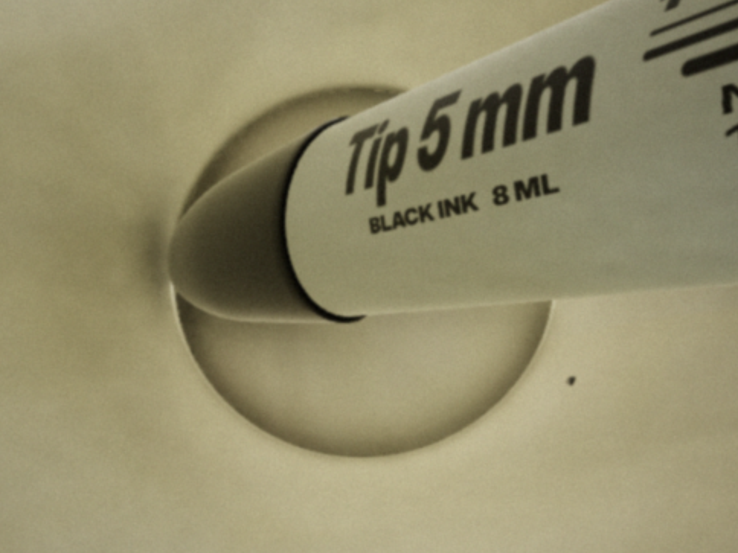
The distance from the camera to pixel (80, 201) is 105 mm.
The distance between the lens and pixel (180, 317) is 135 mm.
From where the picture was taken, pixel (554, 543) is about 62 mm away.
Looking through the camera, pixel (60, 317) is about 94 mm away.
